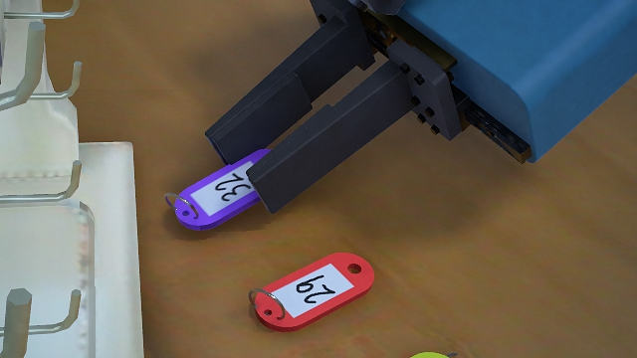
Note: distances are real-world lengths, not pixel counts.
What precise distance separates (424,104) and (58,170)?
0.457 feet

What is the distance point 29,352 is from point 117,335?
0.091ft

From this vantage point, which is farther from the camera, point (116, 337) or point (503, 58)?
point (503, 58)

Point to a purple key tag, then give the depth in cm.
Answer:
(200,203), 36.8 cm

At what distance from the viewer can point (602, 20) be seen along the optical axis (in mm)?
334

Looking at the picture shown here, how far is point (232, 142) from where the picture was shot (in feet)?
1.223

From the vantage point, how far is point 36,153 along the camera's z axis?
354 millimetres

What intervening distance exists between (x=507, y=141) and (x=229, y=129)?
0.103 m

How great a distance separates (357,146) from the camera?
373 millimetres

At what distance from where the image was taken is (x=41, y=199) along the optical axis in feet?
0.742

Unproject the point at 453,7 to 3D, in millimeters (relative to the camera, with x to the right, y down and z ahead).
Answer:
(49, -62, 354)

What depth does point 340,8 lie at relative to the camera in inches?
14.75

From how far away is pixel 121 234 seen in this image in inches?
13.58

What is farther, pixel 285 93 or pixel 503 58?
pixel 285 93

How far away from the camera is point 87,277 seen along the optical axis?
0.333 metres

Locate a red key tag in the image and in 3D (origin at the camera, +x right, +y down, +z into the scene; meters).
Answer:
(332,274), at (0.005, 0.035, 0.357)

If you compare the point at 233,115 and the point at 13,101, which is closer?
the point at 13,101

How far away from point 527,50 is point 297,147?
88 millimetres

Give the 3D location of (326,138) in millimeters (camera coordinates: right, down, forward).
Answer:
(3, -15, 359)
